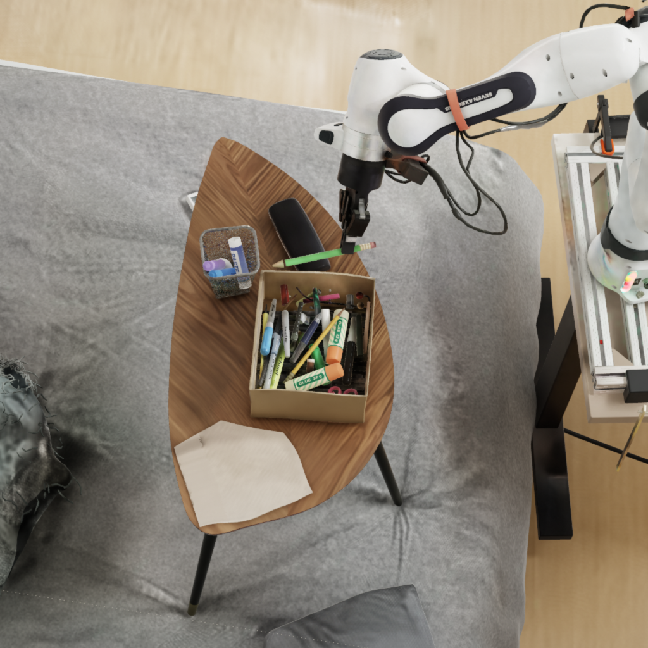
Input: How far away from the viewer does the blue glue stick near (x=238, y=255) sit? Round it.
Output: 12 feet
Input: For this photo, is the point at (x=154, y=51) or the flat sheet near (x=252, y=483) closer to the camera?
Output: the flat sheet near (x=252, y=483)
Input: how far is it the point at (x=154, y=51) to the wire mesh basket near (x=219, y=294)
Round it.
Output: 5 feet
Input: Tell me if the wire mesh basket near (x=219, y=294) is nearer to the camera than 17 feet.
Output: yep
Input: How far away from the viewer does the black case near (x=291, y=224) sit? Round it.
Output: 13 feet
